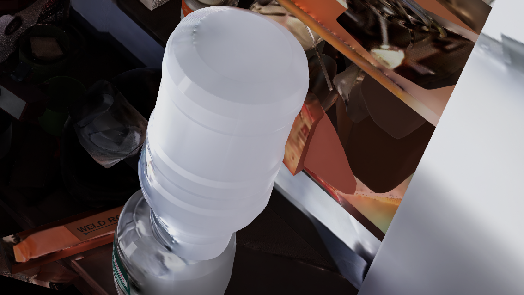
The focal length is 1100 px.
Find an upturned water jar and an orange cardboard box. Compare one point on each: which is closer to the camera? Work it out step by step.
Upturned water jar: pixel (242, 94), depth ≈ 164.6 cm
Orange cardboard box: pixel (62, 243), depth ≈ 216.2 cm
Depths: 164.6 < 216.2
Closer: upturned water jar
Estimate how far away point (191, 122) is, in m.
1.69
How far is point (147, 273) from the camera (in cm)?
198.1
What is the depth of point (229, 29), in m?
1.72
